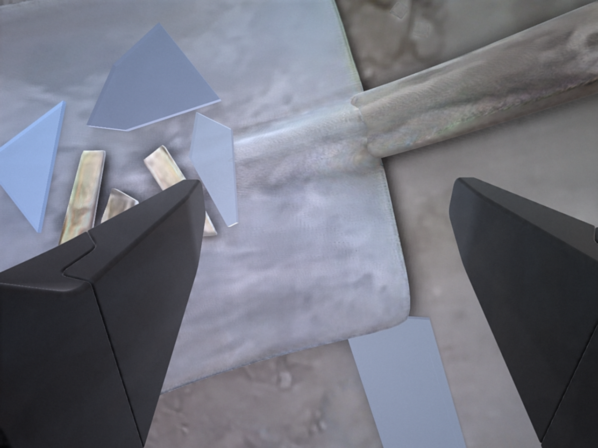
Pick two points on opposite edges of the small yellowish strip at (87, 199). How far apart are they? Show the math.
Actual span ≈ 1.5 cm
Endpoints: (71, 195), (97, 202)
Span in the image = √((97 - 71)² + (202 - 195)²) = 27 px
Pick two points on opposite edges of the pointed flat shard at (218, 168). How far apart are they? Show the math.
Actual span ≈ 2.1 cm
Endpoints: (196, 170), (234, 168)
Span in the image = √((234 - 196)² + (170 - 168)²) = 38 px
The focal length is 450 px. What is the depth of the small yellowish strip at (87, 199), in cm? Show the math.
Distance = focal length · actual span / span in the image = 450 · 1.5 / 27 = 25.0 cm
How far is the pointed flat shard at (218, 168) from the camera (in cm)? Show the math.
Distance = focal length · actual span / span in the image = 450 · 2.1 / 38 = 24.9 cm
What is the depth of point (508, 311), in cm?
8.6
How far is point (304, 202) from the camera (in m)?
0.260
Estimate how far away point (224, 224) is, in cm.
25.8
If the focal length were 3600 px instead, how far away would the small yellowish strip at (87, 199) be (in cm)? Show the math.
Distance = focal length · actual span / span in the image = 3600 · 1.5 / 27 = 200.0 cm
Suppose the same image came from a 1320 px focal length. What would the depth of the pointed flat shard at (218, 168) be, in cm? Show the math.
Distance = focal length · actual span / span in the image = 1320 · 2.1 / 38 = 72.9 cm
